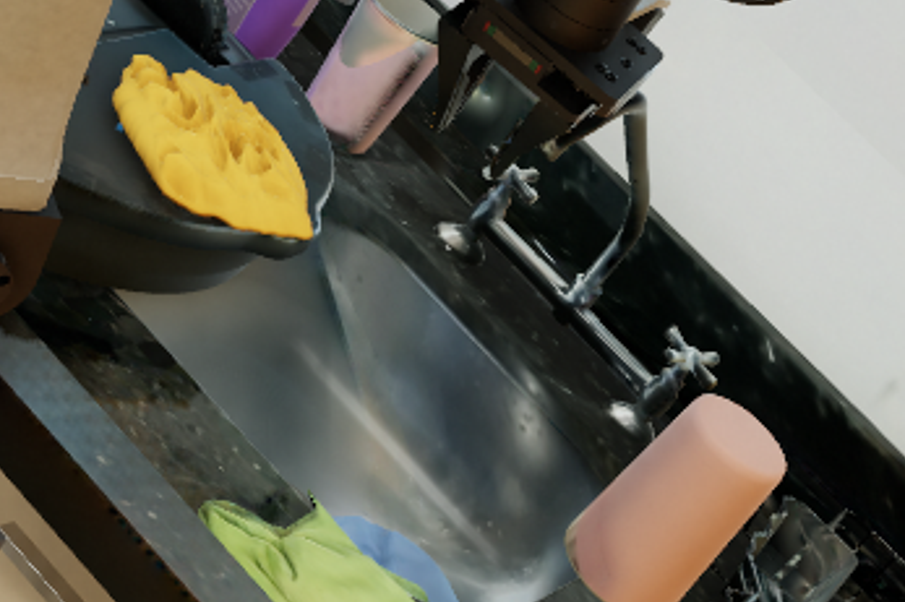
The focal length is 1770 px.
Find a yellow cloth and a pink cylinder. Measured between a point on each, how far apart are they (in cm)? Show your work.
Yellow cloth: pixel (254, 183), depth ≈ 107.6 cm
Pink cylinder: pixel (655, 551), depth ≈ 98.4 cm
Offset in the image plane ≈ 32.9 cm
Depth offset = 107.6 - 98.4 = 9.2 cm
Total distance = √(offset in the image plane² + depth offset²) = √(32.9² + 9.2²) = 34.2 cm
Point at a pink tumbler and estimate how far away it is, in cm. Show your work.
Position in the image: (379, 24)
Edges: (333, 47), (414, 92)
Span in pixels = √((414 - 333)² + (92 - 47)²) = 93 px
Physical span ≈ 6.9 cm
Depth = focal length · physical span / span in pixels = 1770 · 6.9 / 93 = 131.3 cm
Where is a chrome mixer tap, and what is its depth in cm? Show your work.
Position in the image: (541, 277)
Edges: (469, 209), (665, 413)
Span in pixels = √((665 - 469)² + (413 - 209)²) = 283 px
Physical span ≈ 22.5 cm
Depth = focal length · physical span / span in pixels = 1770 · 22.5 / 283 = 140.7 cm
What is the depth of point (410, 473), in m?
1.39
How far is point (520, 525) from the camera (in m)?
1.37
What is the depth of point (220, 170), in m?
1.07
